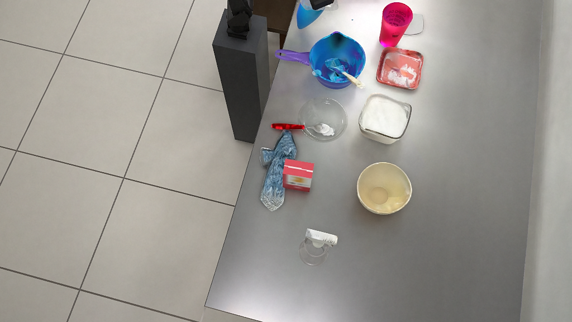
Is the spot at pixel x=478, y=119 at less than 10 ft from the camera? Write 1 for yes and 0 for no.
1
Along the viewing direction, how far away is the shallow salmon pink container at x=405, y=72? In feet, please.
Around 4.9 ft
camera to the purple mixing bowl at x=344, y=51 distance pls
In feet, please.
Around 4.9 ft
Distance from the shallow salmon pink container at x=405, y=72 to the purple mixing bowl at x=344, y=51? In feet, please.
Around 0.6 ft
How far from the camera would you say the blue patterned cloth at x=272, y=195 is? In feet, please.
Around 4.4 ft
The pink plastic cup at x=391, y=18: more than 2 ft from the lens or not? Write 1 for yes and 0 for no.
1
